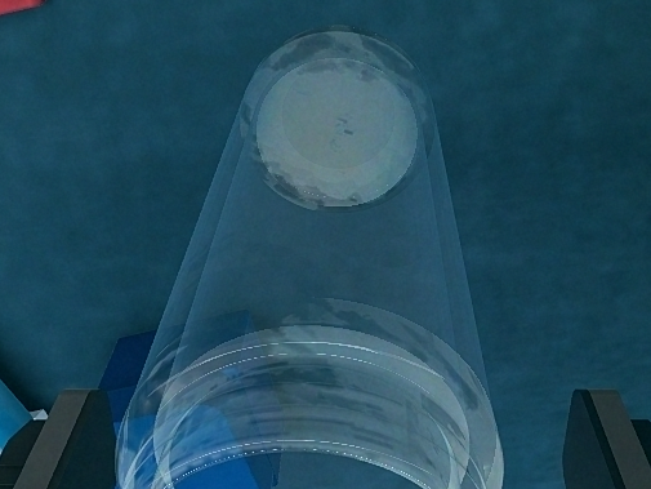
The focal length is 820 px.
How far does the camera sit from the clear cylindrical container at pixel (310, 250) in cm?
Answer:
approx. 14.6 centimetres
Depth reading at the spot at pixel (52, 475) in cm?
Answer:
approx. 12.7 centimetres
distance camera the spot at pixel (117, 412)
Measure in cm.
Answer:
approx. 29.5 centimetres
